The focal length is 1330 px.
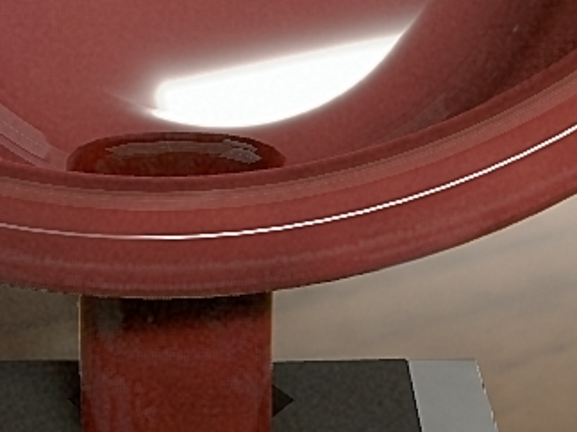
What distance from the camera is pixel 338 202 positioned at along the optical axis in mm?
67

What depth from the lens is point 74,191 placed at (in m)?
0.068

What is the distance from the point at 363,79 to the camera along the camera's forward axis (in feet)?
0.478

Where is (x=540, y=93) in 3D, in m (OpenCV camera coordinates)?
(0.013, -0.006, 0.069)

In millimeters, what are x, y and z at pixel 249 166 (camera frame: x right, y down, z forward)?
(-2, -3, 81)

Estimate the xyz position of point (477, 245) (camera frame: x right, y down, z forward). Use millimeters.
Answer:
(27, 4, 191)

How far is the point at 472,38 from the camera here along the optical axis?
0.478ft

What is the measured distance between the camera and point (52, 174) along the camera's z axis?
6.9cm

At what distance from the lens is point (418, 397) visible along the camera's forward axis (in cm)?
8.8

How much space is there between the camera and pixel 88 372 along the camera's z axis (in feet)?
0.265

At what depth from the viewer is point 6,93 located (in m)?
0.145

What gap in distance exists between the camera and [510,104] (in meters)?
0.069
